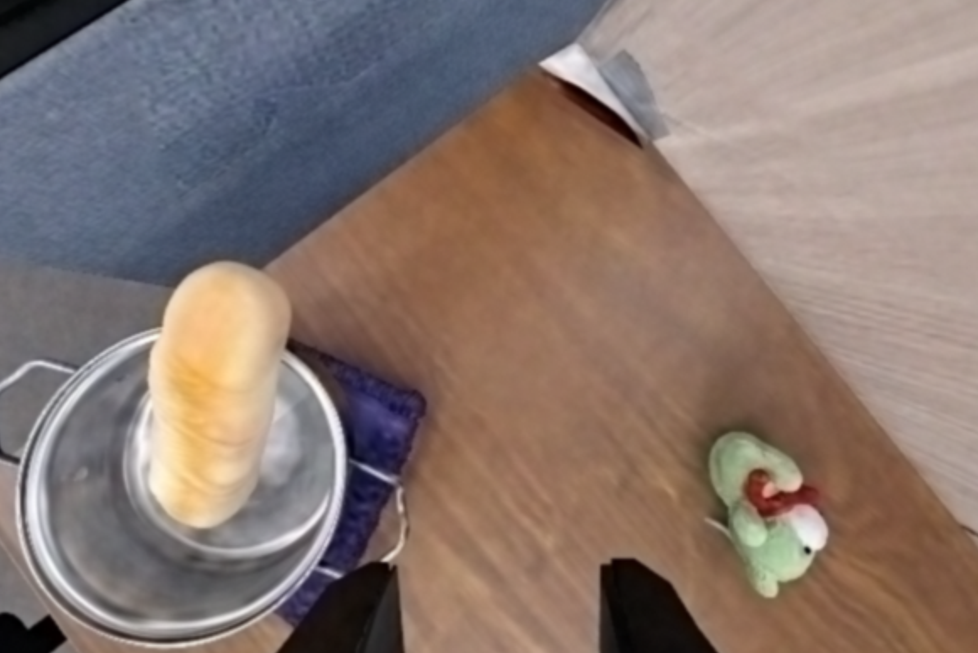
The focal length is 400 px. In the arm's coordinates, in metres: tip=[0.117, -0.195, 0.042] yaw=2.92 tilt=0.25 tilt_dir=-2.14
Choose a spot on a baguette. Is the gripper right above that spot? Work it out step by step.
Baguette: at (225, 382)
Spot straight below the gripper: (489, 441)
Error right in the picture: about -0.075 m
Error up in the picture: about 0.045 m
Picture right, in the arm's axes = (cos(yaw), sin(yaw)) = (cos(2.92), sin(2.92)) = (-0.976, 0.220)
Picture up, in the arm's axes = (-sin(yaw), cos(yaw)) = (-0.220, -0.976)
Move = error right * picture right + error up * picture up = -0.075 * (-0.976, 0.220) + 0.045 * (-0.220, -0.976) = (0.063, -0.060) m
Target = tip + move = (0.117, -0.195) + (0.063, -0.060) = (0.180, -0.255) m
Distance to move = sqrt(0.063^2 + (-0.060)^2) = 0.087 m
Lined up (within 0.02 m)? 0.087 >= 0.02, so no
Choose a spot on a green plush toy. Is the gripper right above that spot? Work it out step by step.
Green plush toy: at (779, 518)
Spot straight below the gripper: (489, 441)
Error right in the picture: about 0.124 m
Error up in the picture: about -0.028 m
Picture right, in the arm's axes = (cos(yaw), sin(yaw)) = (cos(2.92), sin(2.92)) = (-0.976, 0.220)
Picture up, in the arm's axes = (-sin(yaw), cos(yaw)) = (-0.220, -0.976)
Move = error right * picture right + error up * picture up = 0.124 * (-0.976, 0.220) + (-0.028) * (-0.220, -0.976) = (-0.115, 0.055) m
Target = tip + move = (0.117, -0.195) + (-0.115, 0.055) = (0.002, -0.140) m
Distance to move = sqrt((-0.115)^2 + 0.055^2) = 0.127 m
Lined up (within 0.02 m)? 0.127 >= 0.02, so no
